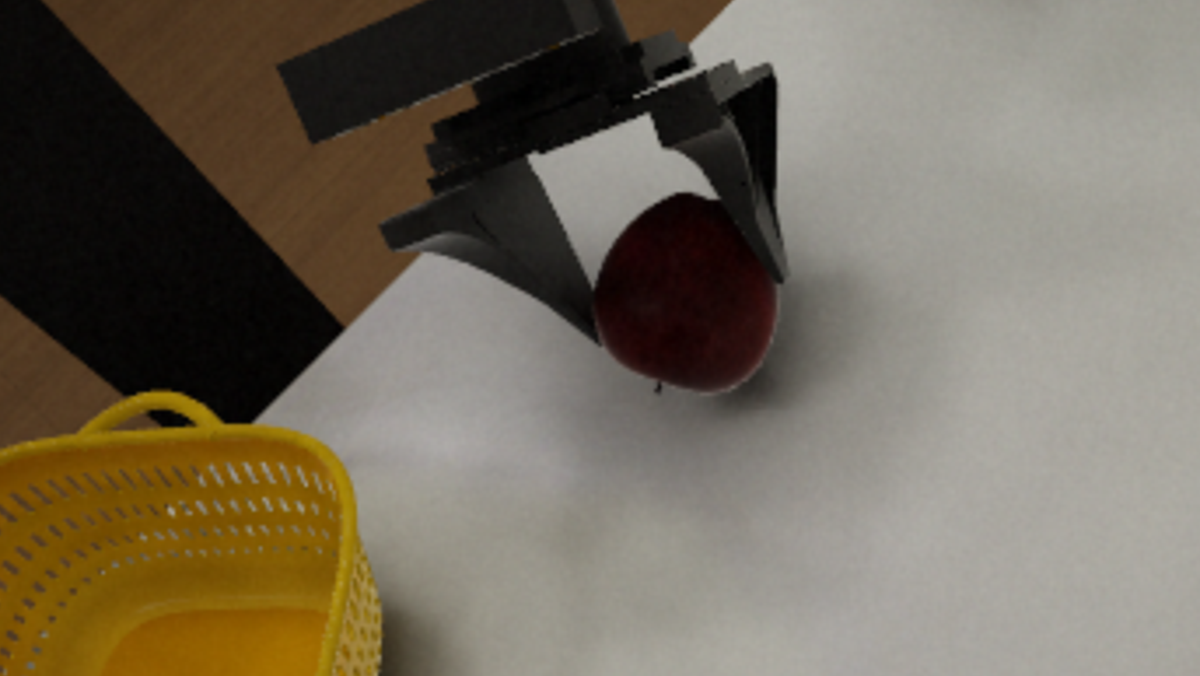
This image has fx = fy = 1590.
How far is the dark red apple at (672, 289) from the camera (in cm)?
59.0
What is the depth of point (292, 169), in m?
1.874
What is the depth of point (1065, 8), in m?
0.675
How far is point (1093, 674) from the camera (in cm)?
53.2
